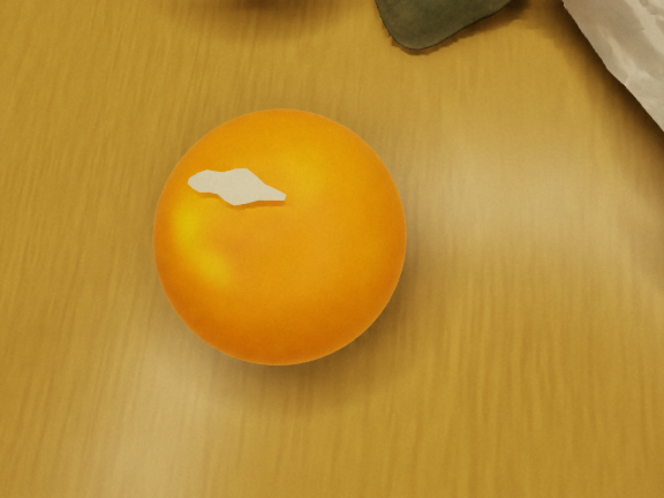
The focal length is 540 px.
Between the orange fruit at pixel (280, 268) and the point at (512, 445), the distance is nine centimetres.
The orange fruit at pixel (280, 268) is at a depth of thirteen centimetres.
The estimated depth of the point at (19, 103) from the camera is twenty-three centimetres.
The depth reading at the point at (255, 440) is eighteen centimetres.
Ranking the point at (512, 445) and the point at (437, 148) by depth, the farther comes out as the point at (437, 148).
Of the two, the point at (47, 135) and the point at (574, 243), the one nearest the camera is the point at (574, 243).
